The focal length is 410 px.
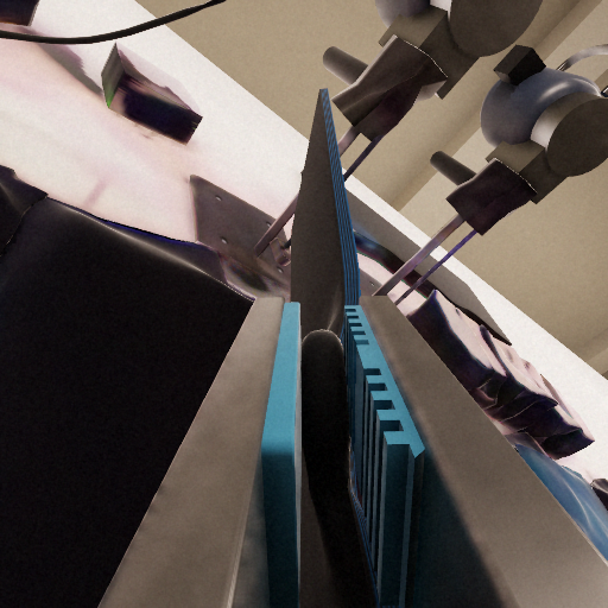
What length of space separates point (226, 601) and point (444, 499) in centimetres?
1.8

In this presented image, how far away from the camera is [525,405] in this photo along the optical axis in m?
0.74

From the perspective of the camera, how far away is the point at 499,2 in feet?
1.24

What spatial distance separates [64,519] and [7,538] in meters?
0.02

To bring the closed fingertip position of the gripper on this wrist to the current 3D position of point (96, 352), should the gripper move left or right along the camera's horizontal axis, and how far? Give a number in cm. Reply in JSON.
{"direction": "left", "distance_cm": 13.8}

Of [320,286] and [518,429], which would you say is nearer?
[320,286]

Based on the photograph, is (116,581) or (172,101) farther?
(172,101)

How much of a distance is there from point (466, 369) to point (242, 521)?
710mm

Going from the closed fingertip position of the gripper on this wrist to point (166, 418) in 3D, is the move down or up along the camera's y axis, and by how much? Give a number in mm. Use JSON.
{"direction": "down", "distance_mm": 65}

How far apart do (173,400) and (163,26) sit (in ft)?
4.51

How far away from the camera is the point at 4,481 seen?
18.7 centimetres

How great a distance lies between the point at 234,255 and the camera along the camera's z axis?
53.8 centimetres

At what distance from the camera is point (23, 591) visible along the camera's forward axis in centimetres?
16.6

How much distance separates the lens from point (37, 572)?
173 mm

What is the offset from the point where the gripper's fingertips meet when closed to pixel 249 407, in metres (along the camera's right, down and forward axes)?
(-0.009, 0.001, -0.043)

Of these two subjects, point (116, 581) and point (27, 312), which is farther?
point (27, 312)

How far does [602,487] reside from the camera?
895mm

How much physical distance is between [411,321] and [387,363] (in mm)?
778

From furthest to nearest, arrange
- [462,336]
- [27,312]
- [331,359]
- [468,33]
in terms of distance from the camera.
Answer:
1. [462,336]
2. [468,33]
3. [27,312]
4. [331,359]

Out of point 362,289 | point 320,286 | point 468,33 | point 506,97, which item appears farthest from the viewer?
point 362,289

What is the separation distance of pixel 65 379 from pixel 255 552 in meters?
0.25

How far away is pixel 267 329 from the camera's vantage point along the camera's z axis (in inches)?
2.52

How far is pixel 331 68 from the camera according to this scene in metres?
0.57

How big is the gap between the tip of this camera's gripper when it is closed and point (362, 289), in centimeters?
70.2

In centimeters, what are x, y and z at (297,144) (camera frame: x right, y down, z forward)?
(-2.2, -52.9, 135.7)

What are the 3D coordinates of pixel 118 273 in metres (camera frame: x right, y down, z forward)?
(-0.149, -0.024, 0.328)

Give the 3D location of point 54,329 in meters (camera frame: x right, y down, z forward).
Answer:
(-0.157, 0.016, 0.257)
